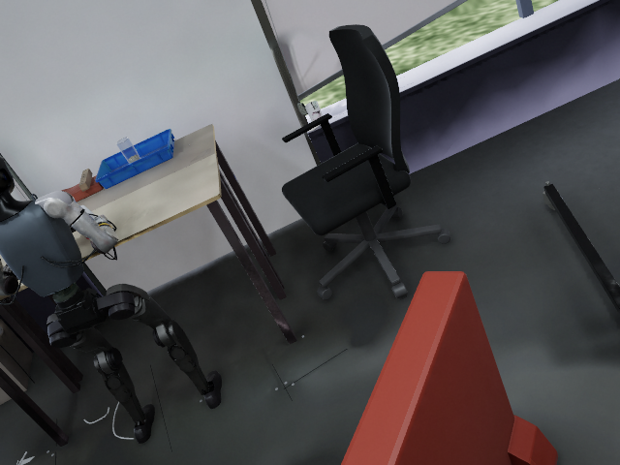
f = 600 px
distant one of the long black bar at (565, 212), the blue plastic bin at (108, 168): The blue plastic bin.
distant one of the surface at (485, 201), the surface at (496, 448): The surface at (485, 201).
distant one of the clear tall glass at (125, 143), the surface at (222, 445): The clear tall glass at (125, 143).
